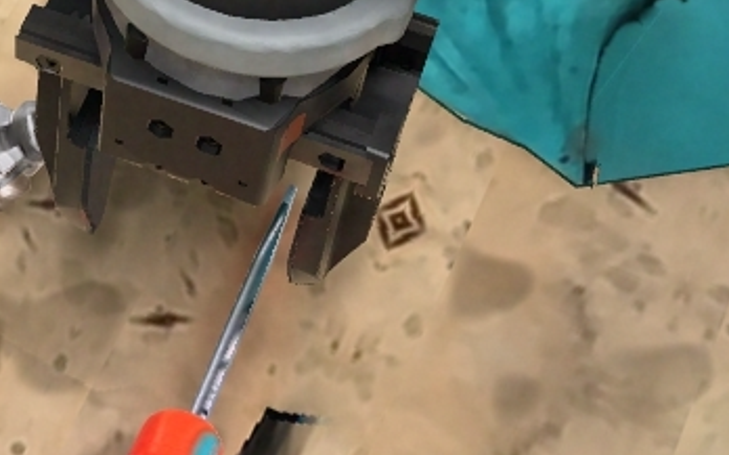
Can you tell how far point (x=459, y=63) is from the camera, in millimetres?
approximately 529 mm
Can you tell how far point (x=195, y=99) is from the camera, in millimetres?
approximately 349 mm
Can you tell how far point (x=172, y=141) is from the camera, in millimetres?
approximately 359 mm
Can you tell how far point (x=143, y=40) is from the camera, in millimetres?
approximately 346 mm
Can you tell how far point (x=558, y=89) is from the camera, in millimetres?
approximately 528 mm
